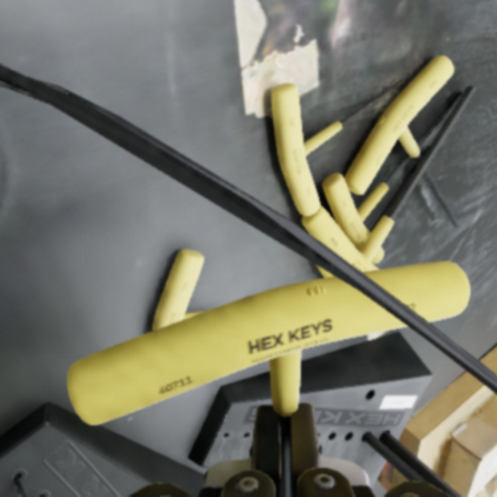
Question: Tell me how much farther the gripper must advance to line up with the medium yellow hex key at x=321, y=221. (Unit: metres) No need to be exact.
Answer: 0.15 metres

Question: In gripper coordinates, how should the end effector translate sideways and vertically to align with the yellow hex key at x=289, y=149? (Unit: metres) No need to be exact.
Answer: right: 0.01 metres and up: 0.09 metres

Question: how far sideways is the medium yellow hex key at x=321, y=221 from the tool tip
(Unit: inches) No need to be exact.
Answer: 1 inch to the right

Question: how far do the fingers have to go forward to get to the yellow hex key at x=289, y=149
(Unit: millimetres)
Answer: 119 millimetres

